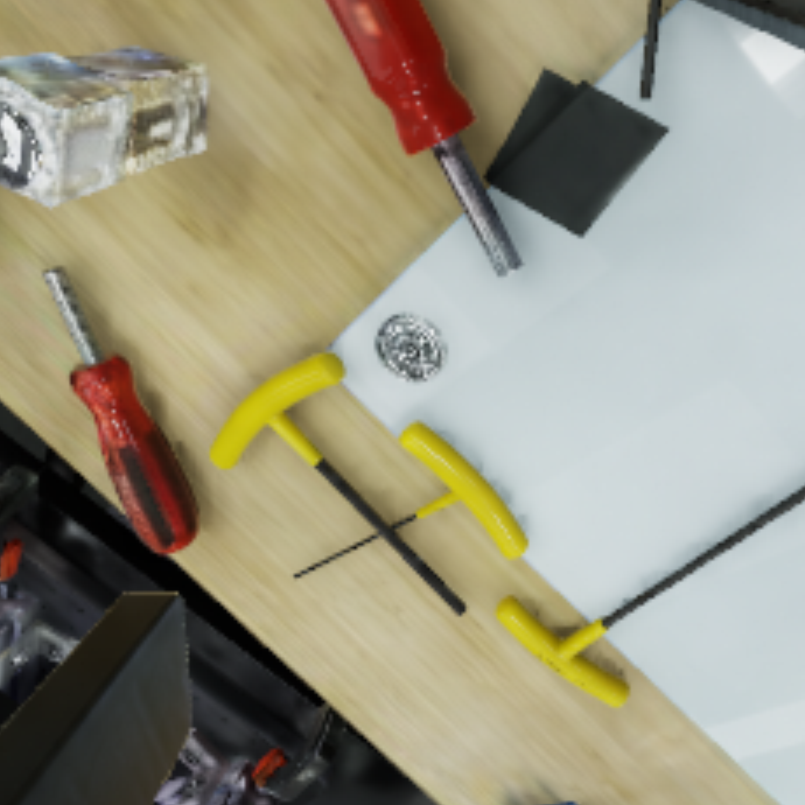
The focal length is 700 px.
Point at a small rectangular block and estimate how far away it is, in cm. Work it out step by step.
Pixel: (138, 92)
Edges: (78, 56), (90, 192)
Size in pixels = sqrt((90 - 78)^2 + (192 - 56)^2) = 137 px
Real size: about 4.9 cm
Depth = focal length * real size / size in pixels = 700 * 4.9 / 137 = 25.0 cm
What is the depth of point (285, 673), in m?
0.482
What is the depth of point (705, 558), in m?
0.297
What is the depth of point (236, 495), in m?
0.381
